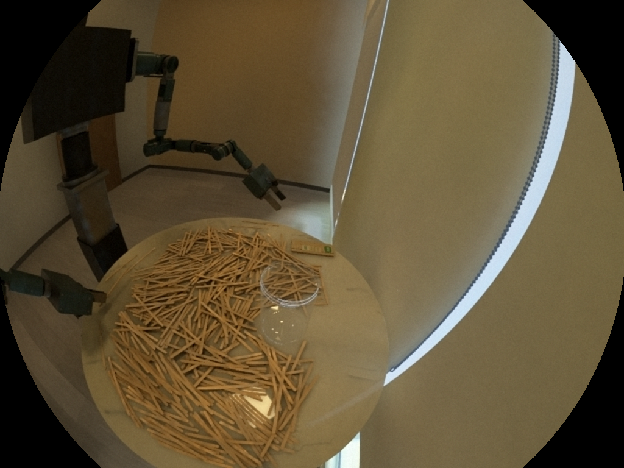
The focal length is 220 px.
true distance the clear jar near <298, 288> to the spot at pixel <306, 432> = 29.3 cm
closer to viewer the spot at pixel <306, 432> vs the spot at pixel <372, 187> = the spot at pixel <306, 432>
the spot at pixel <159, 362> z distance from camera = 30.2 cm
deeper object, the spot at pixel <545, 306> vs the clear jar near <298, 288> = the clear jar near <298, 288>
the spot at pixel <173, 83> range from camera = 56.9 cm
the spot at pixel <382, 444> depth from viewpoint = 27.5 cm
